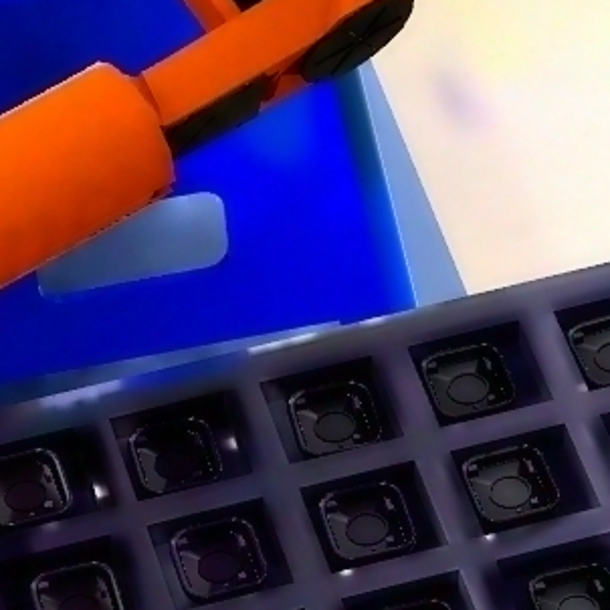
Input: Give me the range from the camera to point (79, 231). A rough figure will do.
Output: 6ft.
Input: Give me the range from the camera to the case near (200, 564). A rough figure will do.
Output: 8ft.
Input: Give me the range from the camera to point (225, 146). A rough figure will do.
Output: 9ft.
